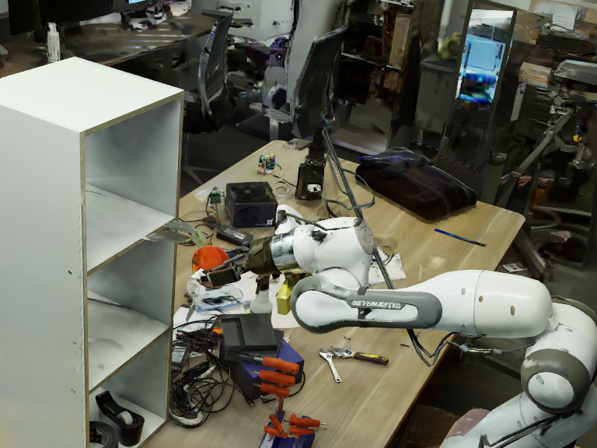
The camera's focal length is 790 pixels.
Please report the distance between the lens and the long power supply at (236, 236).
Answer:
2.89 m
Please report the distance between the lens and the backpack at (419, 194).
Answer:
3.25 m
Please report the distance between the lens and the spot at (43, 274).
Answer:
1.57 m
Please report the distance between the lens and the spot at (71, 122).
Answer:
1.41 m
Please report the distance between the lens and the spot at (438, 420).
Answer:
2.57 m
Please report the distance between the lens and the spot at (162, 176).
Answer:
1.73 m
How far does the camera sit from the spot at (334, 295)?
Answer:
1.30 m
